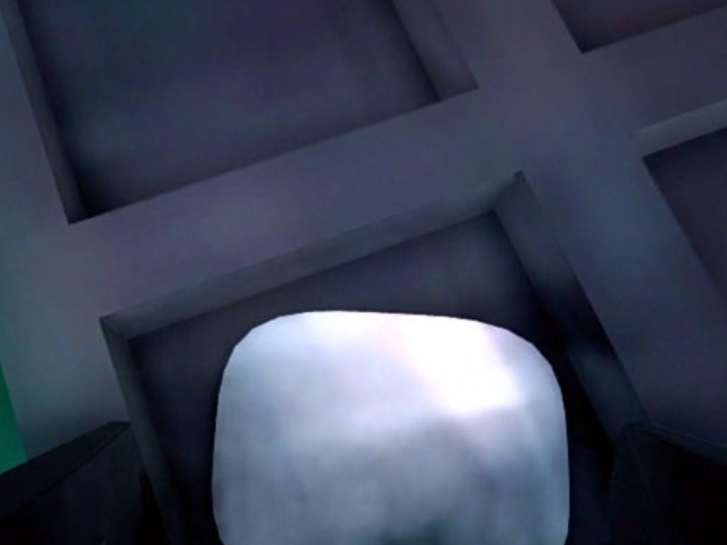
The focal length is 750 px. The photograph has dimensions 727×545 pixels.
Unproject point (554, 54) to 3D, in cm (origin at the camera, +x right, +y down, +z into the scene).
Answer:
(2.8, -3.2, 11.3)

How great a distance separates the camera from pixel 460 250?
0.12 meters

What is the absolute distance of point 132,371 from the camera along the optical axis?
0.11 m

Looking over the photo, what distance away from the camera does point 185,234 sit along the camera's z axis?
10.1 cm

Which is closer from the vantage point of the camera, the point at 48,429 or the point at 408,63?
the point at 48,429

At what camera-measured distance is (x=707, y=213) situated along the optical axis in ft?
0.41

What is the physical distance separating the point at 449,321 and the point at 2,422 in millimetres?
82

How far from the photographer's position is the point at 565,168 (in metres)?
0.11

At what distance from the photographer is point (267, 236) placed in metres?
0.10

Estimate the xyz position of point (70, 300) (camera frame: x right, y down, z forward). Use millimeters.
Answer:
(-39, 4, 97)

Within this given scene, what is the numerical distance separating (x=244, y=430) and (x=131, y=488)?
25 millimetres

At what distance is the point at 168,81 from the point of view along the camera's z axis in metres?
0.12

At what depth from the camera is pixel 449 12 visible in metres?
0.11

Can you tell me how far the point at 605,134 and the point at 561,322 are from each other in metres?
0.03

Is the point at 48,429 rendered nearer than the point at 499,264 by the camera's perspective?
Yes

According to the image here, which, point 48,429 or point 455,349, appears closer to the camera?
point 48,429
